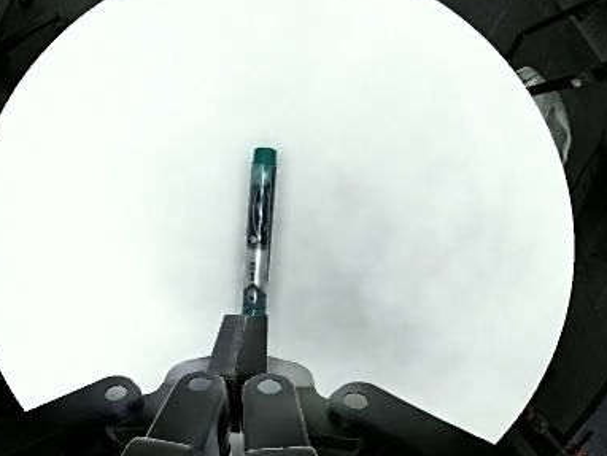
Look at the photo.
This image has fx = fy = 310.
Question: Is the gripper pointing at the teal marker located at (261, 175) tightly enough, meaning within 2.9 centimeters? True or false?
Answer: false

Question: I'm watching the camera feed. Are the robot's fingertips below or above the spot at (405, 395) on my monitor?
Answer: above

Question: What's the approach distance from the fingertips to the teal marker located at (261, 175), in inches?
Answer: approx. 3.0 inches

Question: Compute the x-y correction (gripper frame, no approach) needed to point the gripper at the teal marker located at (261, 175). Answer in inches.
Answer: right: 0.1 inches and up: 2.3 inches

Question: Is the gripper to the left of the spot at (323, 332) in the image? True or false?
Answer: true

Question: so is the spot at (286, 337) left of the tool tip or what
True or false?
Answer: false

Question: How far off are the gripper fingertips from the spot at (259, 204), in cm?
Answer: approx. 8.6 centimeters

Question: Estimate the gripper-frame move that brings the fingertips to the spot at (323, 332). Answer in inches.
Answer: right: 1.8 inches, down: 1.8 inches and forward: 3.5 inches

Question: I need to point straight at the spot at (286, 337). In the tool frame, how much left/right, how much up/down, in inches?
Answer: right: 0.8 inches and down: 2.0 inches

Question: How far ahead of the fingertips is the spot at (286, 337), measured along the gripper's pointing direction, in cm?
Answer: approx. 9.0 centimeters

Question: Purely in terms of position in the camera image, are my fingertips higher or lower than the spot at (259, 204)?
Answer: lower

